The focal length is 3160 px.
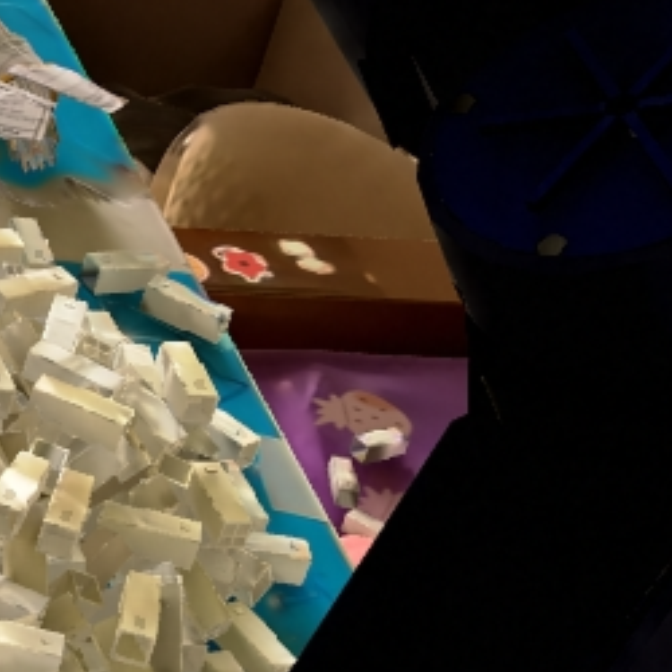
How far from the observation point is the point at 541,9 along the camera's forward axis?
1.297 ft

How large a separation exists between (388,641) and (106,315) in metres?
0.573

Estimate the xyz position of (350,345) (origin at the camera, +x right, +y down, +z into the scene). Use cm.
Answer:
(0.7, 0.5, 154.2)

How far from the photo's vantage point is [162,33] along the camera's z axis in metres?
2.267

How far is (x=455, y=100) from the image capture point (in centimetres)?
37.9

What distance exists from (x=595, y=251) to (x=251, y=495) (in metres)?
0.536

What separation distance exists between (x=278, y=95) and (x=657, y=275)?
6.429 feet

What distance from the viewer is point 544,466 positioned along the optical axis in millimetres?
375

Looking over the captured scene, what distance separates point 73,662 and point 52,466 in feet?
0.223

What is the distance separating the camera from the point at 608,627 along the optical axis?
1.187ft

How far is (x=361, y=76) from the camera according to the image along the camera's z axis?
15.70 inches

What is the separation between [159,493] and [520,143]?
1.532ft

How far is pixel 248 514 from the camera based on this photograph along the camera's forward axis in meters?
0.874

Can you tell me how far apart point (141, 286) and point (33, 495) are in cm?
19.6

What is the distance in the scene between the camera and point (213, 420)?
0.908 metres

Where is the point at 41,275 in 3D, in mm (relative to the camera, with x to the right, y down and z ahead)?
(-82, -17, 885)

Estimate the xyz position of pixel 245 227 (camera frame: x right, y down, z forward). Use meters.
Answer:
(-0.052, -0.062, 1.813)

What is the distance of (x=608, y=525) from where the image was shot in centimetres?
37.0
